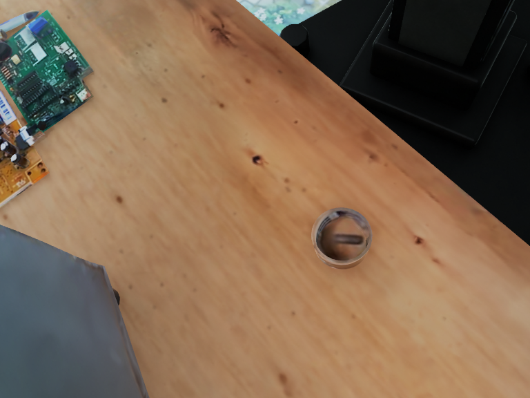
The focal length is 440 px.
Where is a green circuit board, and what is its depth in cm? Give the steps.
Pixel: (50, 96)
Edges: (10, 95), (77, 48)
Size in the image = sqrt((77 - 10)^2 + (95 - 48)^2) = 82 px
Physical size ≈ 7.9 cm
Distance = focal length * physical size / size in the image = 440 * 7.9 / 82 = 42.4 cm
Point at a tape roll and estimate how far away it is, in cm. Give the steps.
Pixel: (337, 241)
Edges: (327, 265), (354, 210)
Size in the image = sqrt((354 - 327)^2 + (265 - 210)^2) = 61 px
Physical size ≈ 4.5 cm
Distance = focal length * physical size / size in the image = 440 * 4.5 / 61 = 32.5 cm
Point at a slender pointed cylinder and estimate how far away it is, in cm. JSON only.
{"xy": [18, 21], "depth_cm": 46.0}
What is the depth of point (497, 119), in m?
0.748
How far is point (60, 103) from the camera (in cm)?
42.0
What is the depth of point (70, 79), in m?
0.428
